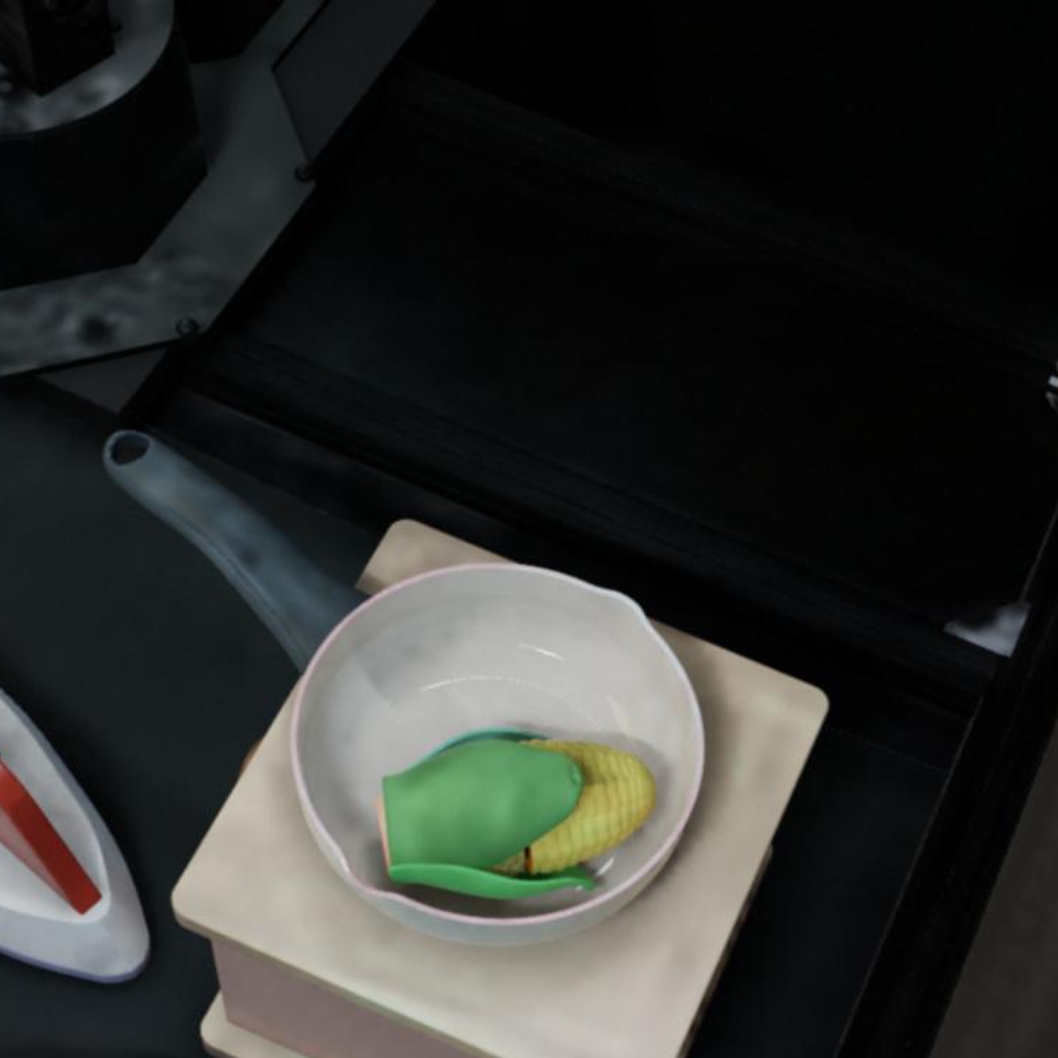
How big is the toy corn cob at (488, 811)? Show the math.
Physical span ≈ 7.1 cm
Endpoints: (377, 795), (633, 832)
Span in the image = √((633 - 377)² + (832 - 795)²) = 259 px
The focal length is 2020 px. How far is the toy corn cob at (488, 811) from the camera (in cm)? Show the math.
Depth = focal length × physical span / span in the image = 2020 × 7.1 / 259 = 55.4 cm
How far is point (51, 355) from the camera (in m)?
0.741
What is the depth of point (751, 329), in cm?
82.7
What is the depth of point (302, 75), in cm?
82.6
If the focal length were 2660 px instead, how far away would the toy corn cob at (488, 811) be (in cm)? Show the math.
Depth = focal length × physical span / span in the image = 2660 × 7.1 / 259 = 72.9 cm
